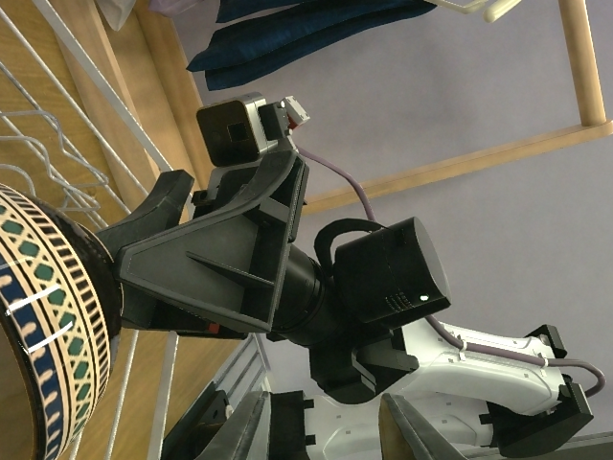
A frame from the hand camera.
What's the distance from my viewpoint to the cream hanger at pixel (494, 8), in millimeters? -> 405 mm.
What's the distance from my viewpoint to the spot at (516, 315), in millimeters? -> 833 mm.
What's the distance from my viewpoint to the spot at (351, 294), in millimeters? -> 334 mm.
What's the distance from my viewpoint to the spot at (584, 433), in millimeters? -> 851 mm.
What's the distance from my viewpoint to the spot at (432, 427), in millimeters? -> 100 mm.
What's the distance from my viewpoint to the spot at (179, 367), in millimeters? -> 656 mm.
